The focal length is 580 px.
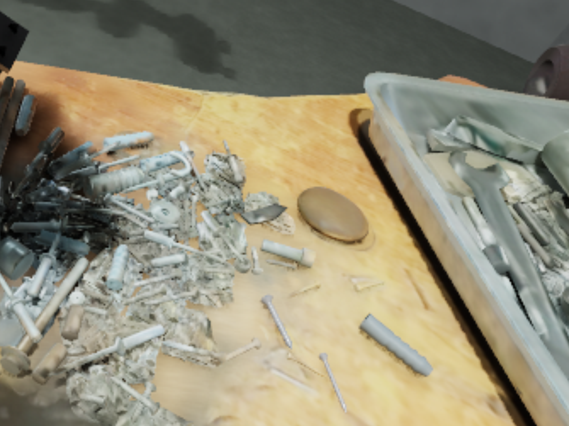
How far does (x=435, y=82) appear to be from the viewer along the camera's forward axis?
0.49 meters

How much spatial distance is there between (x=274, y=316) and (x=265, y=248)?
0.148ft

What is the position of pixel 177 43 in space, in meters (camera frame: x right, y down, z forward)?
(-0.349, -0.550, 1.805)

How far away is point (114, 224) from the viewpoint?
305mm

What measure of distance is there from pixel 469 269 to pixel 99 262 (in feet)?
0.70

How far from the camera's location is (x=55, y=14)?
164.7 cm

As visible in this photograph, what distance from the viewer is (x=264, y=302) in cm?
31.9

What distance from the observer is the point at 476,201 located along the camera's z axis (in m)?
0.47

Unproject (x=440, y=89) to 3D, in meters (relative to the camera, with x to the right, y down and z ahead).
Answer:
(0.116, -0.099, 0.486)

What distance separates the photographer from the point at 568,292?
0.40 m

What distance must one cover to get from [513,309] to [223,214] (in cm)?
15.8

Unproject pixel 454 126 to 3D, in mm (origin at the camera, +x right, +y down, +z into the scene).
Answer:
(128, -71, 499)

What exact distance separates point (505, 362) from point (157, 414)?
19.7 cm

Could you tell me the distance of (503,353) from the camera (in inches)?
13.90

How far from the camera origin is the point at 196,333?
0.29 metres

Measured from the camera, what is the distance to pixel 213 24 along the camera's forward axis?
6.485 ft
